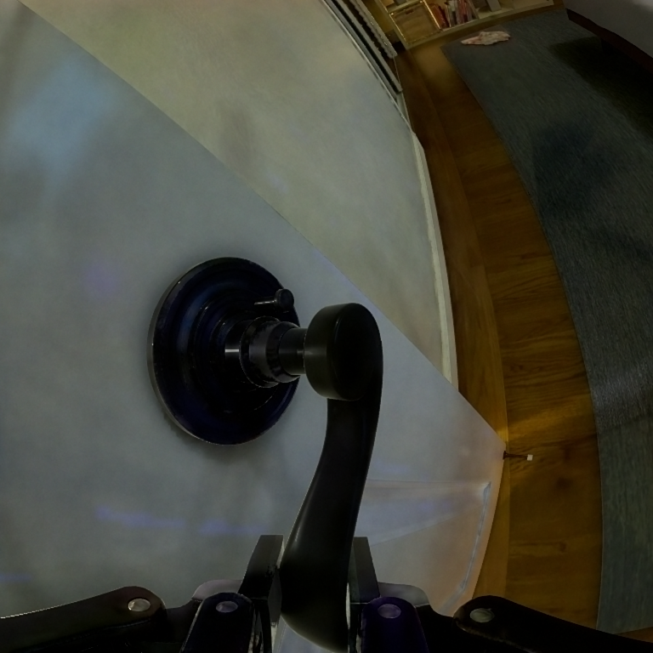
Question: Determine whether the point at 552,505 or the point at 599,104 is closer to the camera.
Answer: The point at 552,505, by the look of it.

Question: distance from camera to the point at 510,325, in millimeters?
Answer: About 922mm from the camera.

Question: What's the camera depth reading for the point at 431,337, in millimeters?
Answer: 827mm, roughly.

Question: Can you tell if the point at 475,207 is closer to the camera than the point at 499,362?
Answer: No.

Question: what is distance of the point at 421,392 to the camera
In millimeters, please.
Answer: Its depth is about 257mm.

